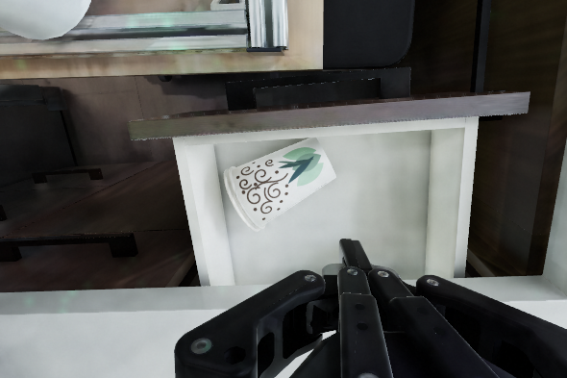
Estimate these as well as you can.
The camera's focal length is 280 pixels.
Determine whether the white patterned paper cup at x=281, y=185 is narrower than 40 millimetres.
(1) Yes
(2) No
2
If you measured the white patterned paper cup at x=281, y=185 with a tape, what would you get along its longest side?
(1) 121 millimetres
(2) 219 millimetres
1
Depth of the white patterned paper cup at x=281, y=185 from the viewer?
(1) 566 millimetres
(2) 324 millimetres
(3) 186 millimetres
2
